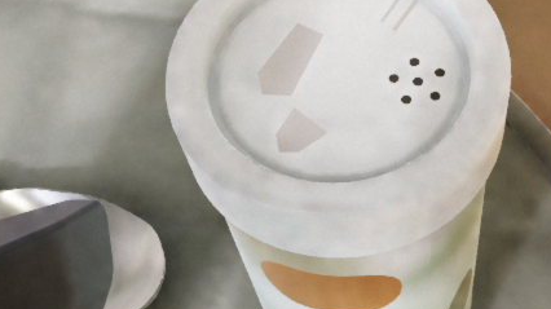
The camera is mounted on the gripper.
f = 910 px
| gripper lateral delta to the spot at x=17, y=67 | Left: 88 mm |
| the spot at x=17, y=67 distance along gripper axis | 121 mm |
